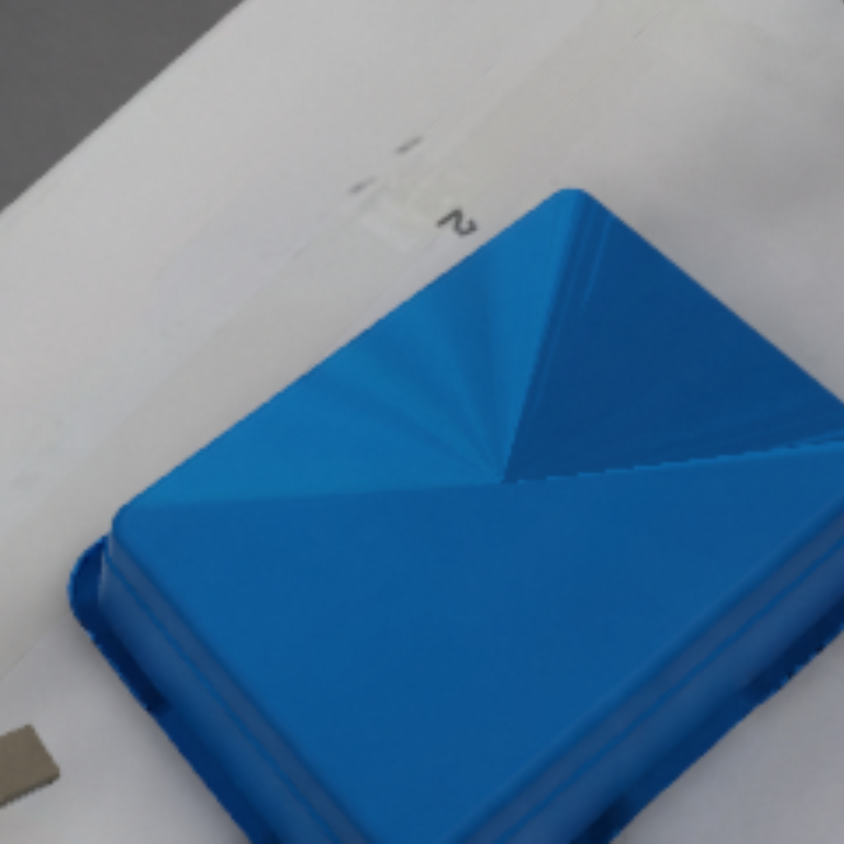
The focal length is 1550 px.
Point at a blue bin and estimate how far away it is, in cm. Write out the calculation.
Position in the image: (523, 418)
Edge pixels: (213, 797), (773, 346)
Span in pixels = sqrt((773 - 213)**2 + (797 - 346)**2) = 719 px
True span ~ 30.1 cm
Distance from the camera = focal length * true span / span in pixels = 1550 * 30.1 / 719 = 64.9 cm
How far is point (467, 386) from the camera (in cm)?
65.8
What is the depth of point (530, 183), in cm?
81.4
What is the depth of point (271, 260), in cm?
79.9
